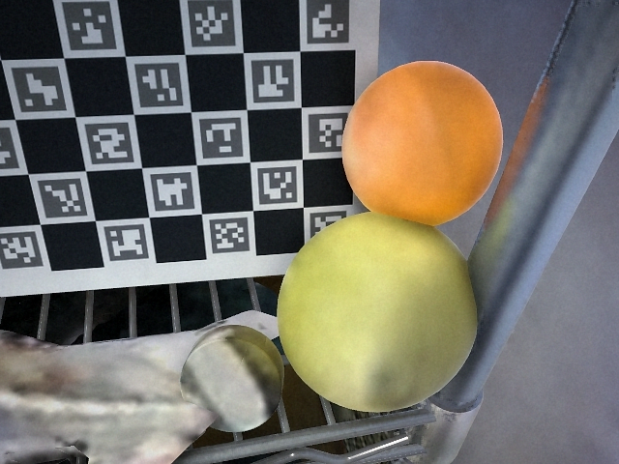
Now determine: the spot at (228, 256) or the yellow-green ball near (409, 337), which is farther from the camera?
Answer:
the spot at (228, 256)
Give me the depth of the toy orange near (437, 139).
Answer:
~7.2 inches
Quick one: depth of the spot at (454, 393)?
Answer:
~9.2 inches
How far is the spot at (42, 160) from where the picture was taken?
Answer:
~8.0 inches
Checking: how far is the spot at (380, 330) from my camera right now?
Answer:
~7.3 inches
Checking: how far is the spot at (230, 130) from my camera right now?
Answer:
~8.2 inches
